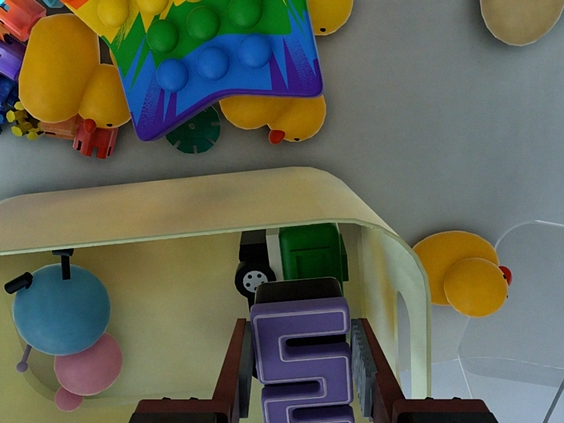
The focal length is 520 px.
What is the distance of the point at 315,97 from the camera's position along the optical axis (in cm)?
21.0

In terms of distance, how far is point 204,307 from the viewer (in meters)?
0.31

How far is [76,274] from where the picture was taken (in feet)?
0.90

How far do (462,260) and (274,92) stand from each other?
0.14m

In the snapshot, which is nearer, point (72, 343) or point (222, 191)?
point (222, 191)

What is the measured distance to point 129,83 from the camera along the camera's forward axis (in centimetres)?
21.8

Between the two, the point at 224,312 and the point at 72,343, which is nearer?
the point at 72,343

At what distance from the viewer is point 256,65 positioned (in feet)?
0.67

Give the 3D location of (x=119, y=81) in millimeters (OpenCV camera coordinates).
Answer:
(-76, -61, 243)

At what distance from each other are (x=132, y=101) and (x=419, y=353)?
158 millimetres

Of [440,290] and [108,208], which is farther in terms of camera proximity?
[440,290]

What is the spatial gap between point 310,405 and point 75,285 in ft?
0.44

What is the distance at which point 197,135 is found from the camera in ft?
0.89

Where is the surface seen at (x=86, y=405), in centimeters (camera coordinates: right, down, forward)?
(-12.3, 12.2, 32.8)

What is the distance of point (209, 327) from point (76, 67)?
165 mm

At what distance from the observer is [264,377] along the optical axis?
0.22 metres

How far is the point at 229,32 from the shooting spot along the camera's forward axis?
208 mm

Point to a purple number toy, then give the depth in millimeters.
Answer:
(290,327), 210 millimeters
